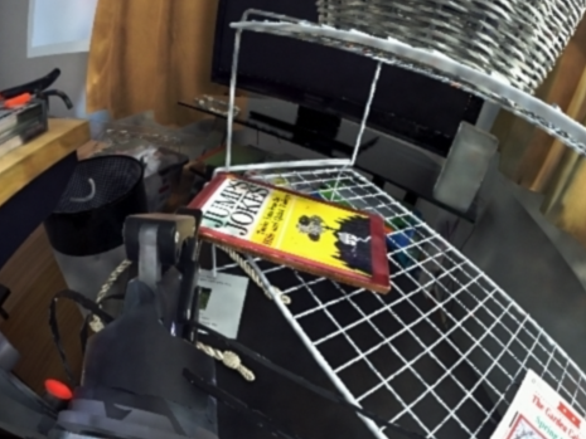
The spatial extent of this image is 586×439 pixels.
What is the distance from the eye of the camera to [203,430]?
99mm

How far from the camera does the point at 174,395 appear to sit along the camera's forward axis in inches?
3.97

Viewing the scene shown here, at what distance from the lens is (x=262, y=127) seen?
2.964 ft

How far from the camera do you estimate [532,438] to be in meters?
0.130

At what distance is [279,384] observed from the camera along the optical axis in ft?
1.162

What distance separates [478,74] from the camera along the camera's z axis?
0.083m

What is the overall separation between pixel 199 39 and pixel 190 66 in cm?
13.6

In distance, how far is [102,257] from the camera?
25.06 inches

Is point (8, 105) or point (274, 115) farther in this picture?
point (274, 115)

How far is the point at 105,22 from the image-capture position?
1179mm

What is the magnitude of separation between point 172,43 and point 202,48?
0.523 ft

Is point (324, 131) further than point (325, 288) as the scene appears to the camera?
Yes

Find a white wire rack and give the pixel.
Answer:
(345, 393)

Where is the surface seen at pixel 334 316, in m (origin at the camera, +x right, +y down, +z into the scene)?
(0.067, 0.159, 0.468)

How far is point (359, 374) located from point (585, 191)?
0.436m

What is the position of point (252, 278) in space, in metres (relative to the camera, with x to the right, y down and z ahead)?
(-0.071, 0.102, 0.508)

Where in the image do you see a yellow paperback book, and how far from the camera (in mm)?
[282,224], 254 mm

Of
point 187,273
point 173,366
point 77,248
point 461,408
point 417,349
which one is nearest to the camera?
point 173,366

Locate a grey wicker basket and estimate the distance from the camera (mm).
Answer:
(546, 22), 97 mm

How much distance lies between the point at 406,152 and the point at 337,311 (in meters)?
0.729
